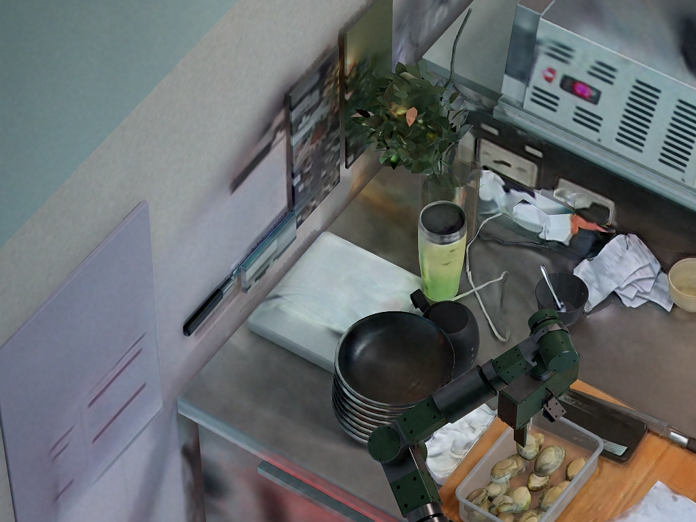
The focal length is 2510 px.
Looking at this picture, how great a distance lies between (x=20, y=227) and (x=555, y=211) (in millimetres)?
1347

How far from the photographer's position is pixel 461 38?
15.911ft

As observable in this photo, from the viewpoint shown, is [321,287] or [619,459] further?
[321,287]

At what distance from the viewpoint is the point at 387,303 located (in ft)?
15.231

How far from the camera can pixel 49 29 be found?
3.595 meters

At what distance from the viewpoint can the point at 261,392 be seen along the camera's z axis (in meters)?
4.547

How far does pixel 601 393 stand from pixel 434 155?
535mm

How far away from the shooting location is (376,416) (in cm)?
433.9

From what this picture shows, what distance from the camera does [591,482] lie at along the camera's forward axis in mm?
4367

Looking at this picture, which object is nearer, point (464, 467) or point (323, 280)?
point (464, 467)

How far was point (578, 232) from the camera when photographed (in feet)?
15.584

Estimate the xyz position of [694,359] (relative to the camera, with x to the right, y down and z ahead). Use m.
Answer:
(0.634, 0.180, 4.592)

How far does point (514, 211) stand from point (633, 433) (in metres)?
0.551

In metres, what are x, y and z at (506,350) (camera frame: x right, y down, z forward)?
(0.290, 0.164, 4.607)

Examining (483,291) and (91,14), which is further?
(483,291)

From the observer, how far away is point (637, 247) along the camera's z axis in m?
4.686

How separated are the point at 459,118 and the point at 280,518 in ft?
2.686
